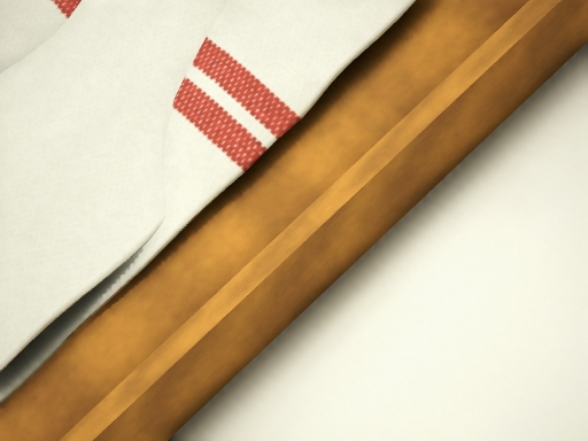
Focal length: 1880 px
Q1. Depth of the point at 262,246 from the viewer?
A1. 0.561 m

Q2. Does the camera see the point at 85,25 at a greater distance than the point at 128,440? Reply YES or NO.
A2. YES

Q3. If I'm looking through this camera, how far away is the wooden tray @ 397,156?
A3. 0.543 m

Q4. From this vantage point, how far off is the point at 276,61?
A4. 0.584 m

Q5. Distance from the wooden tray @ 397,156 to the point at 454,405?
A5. 0.075 m

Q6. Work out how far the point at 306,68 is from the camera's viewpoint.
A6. 0.581 m

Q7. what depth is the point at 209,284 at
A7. 0.559 m

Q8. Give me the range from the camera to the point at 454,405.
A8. 0.520 m

